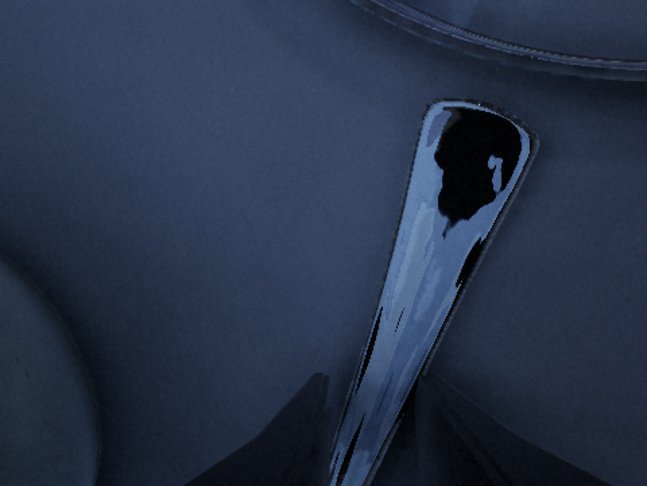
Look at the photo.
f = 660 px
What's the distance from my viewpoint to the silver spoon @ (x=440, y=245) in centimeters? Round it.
11 centimeters
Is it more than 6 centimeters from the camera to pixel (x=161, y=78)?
yes
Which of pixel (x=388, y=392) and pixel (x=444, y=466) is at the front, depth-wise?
pixel (x=444, y=466)
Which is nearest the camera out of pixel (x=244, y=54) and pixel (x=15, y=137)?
pixel (x=244, y=54)
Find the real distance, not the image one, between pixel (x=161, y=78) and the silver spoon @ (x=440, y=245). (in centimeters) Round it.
6 centimeters
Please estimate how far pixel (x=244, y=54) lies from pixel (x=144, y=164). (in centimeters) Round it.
3 centimeters
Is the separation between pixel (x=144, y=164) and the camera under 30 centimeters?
yes
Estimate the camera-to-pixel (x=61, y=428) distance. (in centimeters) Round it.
12 centimeters
